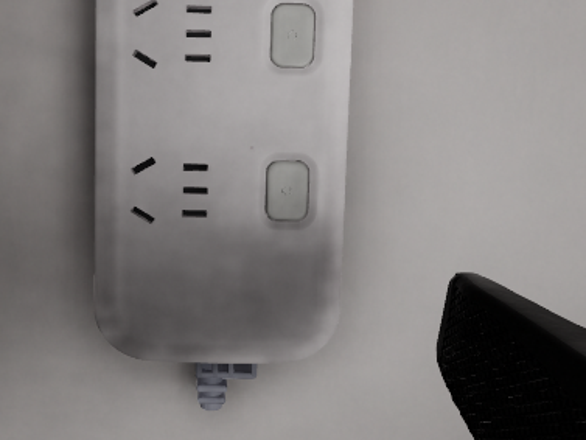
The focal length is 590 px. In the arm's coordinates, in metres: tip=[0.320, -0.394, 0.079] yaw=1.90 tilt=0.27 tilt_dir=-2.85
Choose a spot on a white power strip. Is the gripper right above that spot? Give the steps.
White power strip: pixel (247, 137)
Spot straight below the gripper: (210, 271)
Gap right in the picture ≈ 0.009 m
Gap up in the picture ≈ 0.037 m
Picture right, in the arm's axes = (cos(yaw), sin(yaw)) = (cos(1.90), sin(1.90)) = (-0.323, 0.946)
Picture up, in the arm's axes = (-sin(yaw), cos(yaw)) = (-0.946, -0.323)
Move = gap right · picture right + gap up · picture up = 0.009 · (-0.323, 0.946) + 0.037 · (-0.946, -0.323) = (-0.038, -0.003) m
Target = tip + move = (0.320, -0.394) + (-0.038, -0.003) = (0.282, -0.397) m
Length of the move = √((-0.038)² + (-0.003)²) = 0.038 m
Lined up (within 0.02 m)? 0.038 ≥ 0.02, so no
